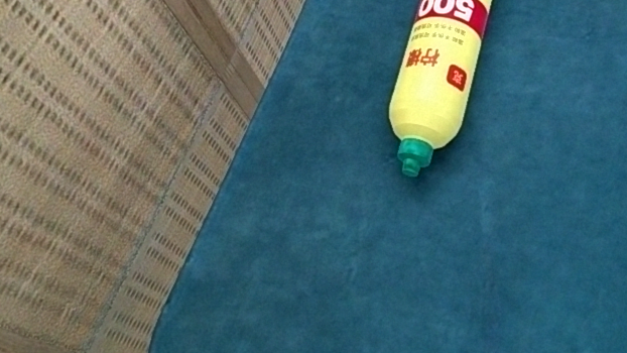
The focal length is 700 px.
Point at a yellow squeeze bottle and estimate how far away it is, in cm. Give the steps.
Location: (456, 42)
Edge pixels: (414, 21), (481, 40)
Size in the image = sqrt((481 - 414)^2 + (40 - 21)^2) = 70 px
Real size ≈ 5.8 cm
Distance = focal length * real size / size in the image = 700 * 5.8 / 70 = 58.0 cm
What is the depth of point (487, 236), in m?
0.535
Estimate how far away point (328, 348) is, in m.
0.517
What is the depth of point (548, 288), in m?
0.508
